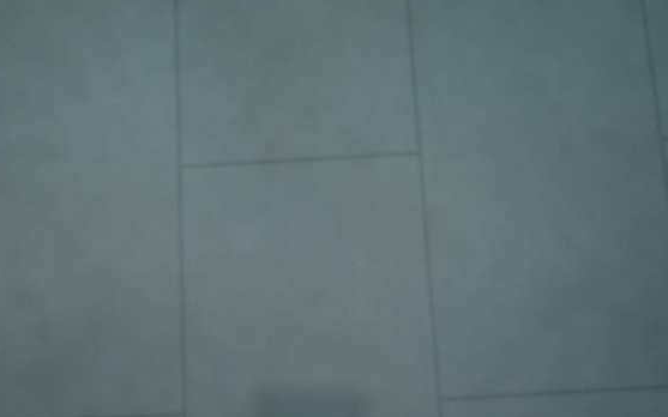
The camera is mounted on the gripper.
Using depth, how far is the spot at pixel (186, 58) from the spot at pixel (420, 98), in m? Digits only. 0.308
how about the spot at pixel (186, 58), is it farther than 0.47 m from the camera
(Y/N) Y
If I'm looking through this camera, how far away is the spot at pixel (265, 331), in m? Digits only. 0.937
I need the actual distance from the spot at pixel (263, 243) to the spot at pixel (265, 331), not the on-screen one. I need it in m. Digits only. 0.108
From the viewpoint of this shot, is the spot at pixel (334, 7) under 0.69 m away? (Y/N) N
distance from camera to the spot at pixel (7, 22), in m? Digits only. 1.015
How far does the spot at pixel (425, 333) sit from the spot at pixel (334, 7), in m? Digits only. 0.438
